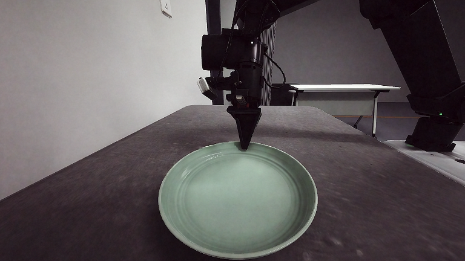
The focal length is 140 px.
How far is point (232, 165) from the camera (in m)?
0.256
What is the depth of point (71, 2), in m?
0.322
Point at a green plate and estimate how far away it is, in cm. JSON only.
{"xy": [194, 194], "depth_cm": 19.9}
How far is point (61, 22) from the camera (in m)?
0.305
